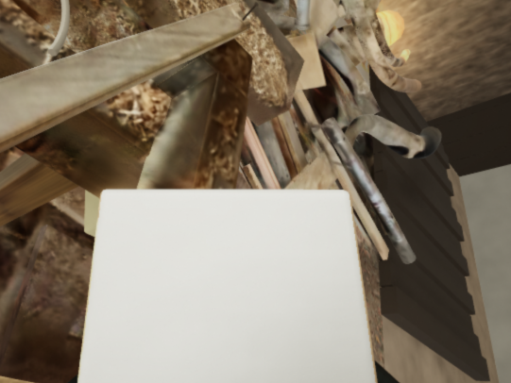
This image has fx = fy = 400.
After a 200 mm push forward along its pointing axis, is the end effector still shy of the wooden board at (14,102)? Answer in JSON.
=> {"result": false}
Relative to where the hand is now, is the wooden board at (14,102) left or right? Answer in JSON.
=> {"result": "left"}
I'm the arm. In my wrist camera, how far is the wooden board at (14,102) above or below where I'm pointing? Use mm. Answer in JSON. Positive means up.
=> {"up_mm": 41}
